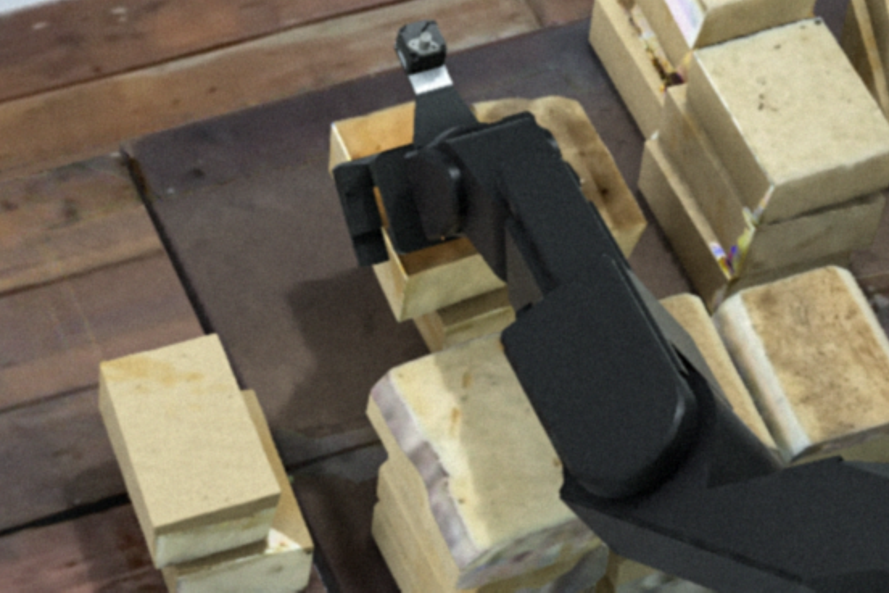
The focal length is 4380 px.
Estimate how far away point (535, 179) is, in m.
2.63
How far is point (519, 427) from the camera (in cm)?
269.1
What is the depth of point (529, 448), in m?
2.68
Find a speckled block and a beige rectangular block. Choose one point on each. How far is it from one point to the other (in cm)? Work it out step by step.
Speckled block: pixel (802, 89), depth ≈ 295.0 cm
Beige rectangular block: pixel (836, 224), depth ≈ 296.3 cm
Difference in the image plane ≈ 9.4 cm
Depth difference = 296.3 - 295.0 = 1.3 cm
Straight-line distance = √(difference in the image plane² + depth difference²) = √(9.4² + 1.3²) = 9.5 cm
